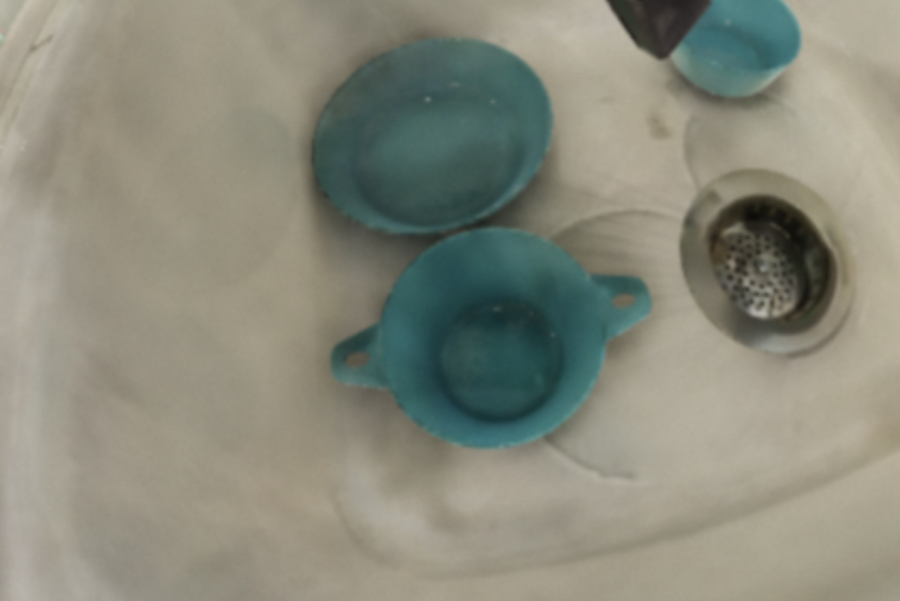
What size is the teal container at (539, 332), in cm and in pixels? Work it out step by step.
Real size: about 10.1 cm
Edge pixels: (419, 427), (555, 243)
Size in pixels = sqrt((555 - 419)^2 + (427 - 243)^2) = 229 px
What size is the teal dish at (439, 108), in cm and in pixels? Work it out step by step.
Real size: about 14.6 cm
Edge pixels: (315, 175), (549, 97)
Size in pixels = sqrt((549 - 315)^2 + (175 - 97)^2) = 247 px
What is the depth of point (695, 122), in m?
0.293
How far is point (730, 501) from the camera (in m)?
0.193
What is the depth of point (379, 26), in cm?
34.2
